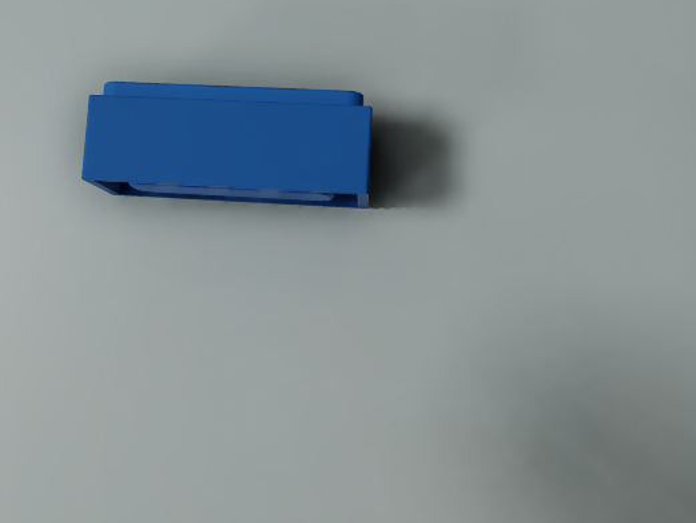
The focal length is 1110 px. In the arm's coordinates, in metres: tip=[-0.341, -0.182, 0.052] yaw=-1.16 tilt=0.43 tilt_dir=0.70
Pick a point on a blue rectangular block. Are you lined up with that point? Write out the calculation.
Blue rectangular block: at (144, 154)
Spot straight below the gripper: (257, 382)
Error right in the image ≈ -0.011 m
Error up in the image ≈ 0.025 m
Image right, in the arm's axes = (cos(yaw), sin(yaw)) = (cos(-1.16), sin(-1.16)) = (0.399, -0.917)
Image up, in the arm's axes = (-sin(yaw), cos(yaw)) = (0.917, 0.399)
Move = error right × image right + error up × image up = -0.011 × (0.399, -0.917) + 0.025 × (0.917, 0.399) = (0.019, 0.020) m
Target = tip + move = (-0.341, -0.182) + (0.019, 0.020) = (-0.322, -0.162) m
Distance to move = √(0.019² + 0.020²) = 0.028 m
Lined up (within 0.02 m)? 0.028 ≥ 0.02, so no
